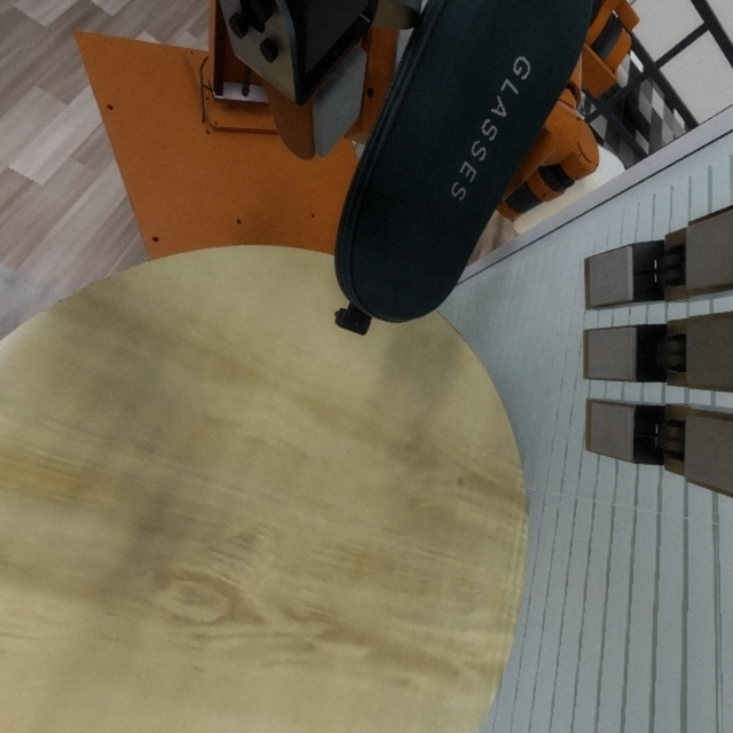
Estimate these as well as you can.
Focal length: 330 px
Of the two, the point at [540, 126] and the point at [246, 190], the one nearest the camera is the point at [540, 126].
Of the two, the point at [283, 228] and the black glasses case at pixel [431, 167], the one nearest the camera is the black glasses case at pixel [431, 167].
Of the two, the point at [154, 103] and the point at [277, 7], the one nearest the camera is the point at [277, 7].
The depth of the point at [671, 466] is 15.0 cm.
